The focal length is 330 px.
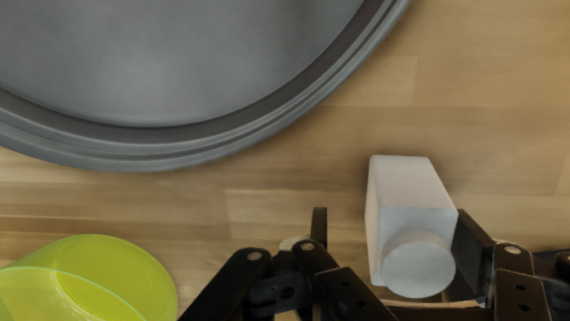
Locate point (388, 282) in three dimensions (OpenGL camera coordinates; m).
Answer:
(0.045, -0.052, -0.136)

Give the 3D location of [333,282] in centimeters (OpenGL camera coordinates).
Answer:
(1.4, -3.4, -9.2)

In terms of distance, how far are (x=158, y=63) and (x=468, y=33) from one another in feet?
0.517

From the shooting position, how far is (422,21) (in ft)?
0.499

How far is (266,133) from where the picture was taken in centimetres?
17.7

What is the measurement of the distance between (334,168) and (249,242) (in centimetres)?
8.1

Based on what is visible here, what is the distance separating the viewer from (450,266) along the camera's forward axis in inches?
5.03

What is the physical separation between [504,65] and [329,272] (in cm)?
13.8

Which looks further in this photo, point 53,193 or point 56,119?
point 53,193

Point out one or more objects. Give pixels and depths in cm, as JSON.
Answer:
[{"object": "white small bottle", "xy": [414, 192], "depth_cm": 14.5}]

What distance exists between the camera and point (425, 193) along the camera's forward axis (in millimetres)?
143

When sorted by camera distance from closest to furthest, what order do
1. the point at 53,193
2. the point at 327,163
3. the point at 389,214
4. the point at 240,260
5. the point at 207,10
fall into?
1. the point at 240,260
2. the point at 389,214
3. the point at 207,10
4. the point at 327,163
5. the point at 53,193

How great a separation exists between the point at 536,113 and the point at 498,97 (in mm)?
22

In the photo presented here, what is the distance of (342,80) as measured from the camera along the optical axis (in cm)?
15.8

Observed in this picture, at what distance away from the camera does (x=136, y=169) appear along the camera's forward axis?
0.200 meters

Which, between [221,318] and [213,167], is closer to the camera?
[221,318]

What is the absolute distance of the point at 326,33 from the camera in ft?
0.525

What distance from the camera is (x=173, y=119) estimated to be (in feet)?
0.637
